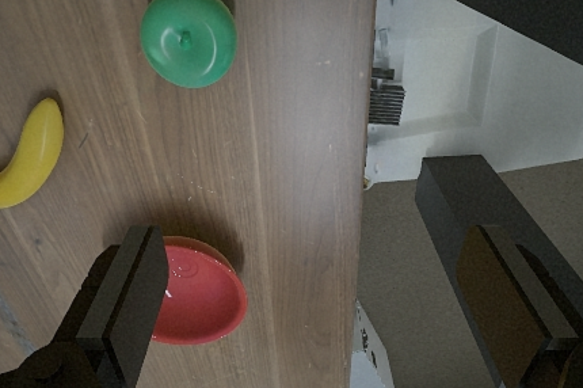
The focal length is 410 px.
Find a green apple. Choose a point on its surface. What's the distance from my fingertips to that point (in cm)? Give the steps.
Where the fingertips would meet: at (312, 234), depth ~ 12.1 cm
Green apple: at (204, 44), depth ~ 28.1 cm
Forward = object depth - fingertip depth = 28.1 - 12.1 = 16.0 cm
Right of the fingertips ~ -6.4 cm
Down from the fingertips ~ -11.1 cm
Total distance = sqrt(forward**2 + right**2 + down**2) = sqrt(16.0**2 + (-6.4)**2 + (-11.1)**2) = 20.5 cm
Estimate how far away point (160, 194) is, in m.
0.436
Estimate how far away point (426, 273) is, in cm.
169.1
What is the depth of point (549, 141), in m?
0.953
